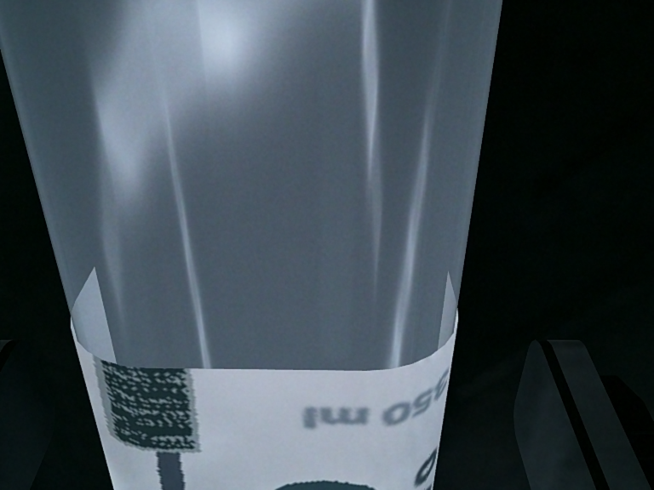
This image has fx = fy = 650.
So how far away from us is pixel (649,22) in this picture?
Answer: 107mm.
Can you tell me whether pixel (442,473) or pixel (257,436) is closer to the camera?
Answer: Pixel (257,436).
How far does pixel (501,266) lie from the point of view of this shot?
Answer: 134mm.
